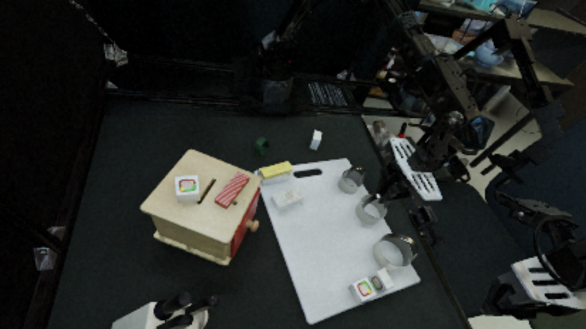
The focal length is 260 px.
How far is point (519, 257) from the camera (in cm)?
89.4
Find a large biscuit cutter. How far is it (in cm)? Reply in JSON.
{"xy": [401, 245], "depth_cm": 57.3}
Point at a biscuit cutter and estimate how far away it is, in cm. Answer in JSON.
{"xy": [359, 210], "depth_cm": 59.0}
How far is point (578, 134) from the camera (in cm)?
80.6
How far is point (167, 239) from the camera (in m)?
0.478
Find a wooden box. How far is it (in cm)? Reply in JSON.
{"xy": [184, 222], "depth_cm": 39.8}
